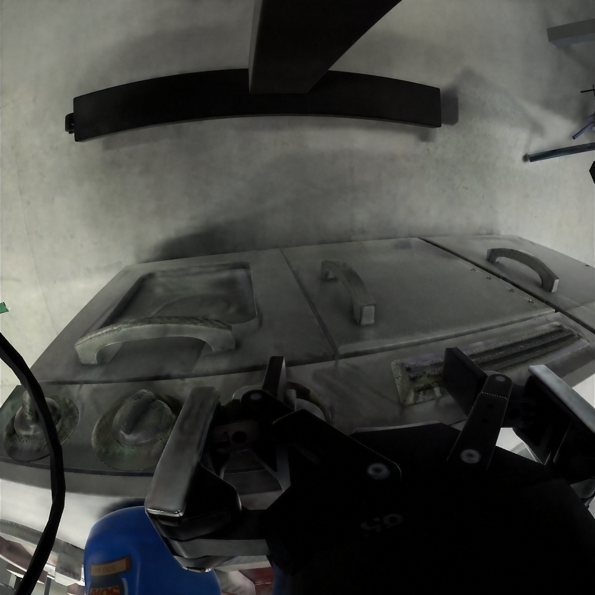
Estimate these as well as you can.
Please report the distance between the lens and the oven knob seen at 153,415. 14.1 centimetres
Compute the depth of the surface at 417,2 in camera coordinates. 35.5 centimetres
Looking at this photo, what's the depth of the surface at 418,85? 37.3 centimetres
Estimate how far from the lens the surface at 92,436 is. 13.1 centimetres
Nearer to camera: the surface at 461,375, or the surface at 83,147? the surface at 461,375
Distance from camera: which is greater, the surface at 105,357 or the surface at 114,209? the surface at 114,209
